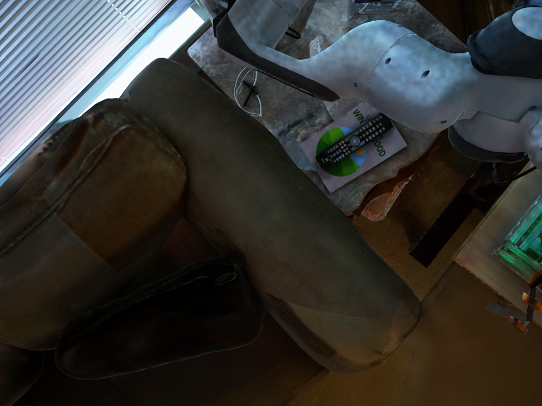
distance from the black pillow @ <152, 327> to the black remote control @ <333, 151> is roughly 2.0 feet
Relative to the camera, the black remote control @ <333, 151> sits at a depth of 3.6 feet.
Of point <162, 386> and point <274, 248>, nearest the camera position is point <274, 248>.
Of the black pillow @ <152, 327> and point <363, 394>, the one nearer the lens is the black pillow @ <152, 327>.
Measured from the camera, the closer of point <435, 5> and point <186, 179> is point <186, 179>.
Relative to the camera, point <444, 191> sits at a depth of 5.3 feet.
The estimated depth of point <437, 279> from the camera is 5.2 feet.
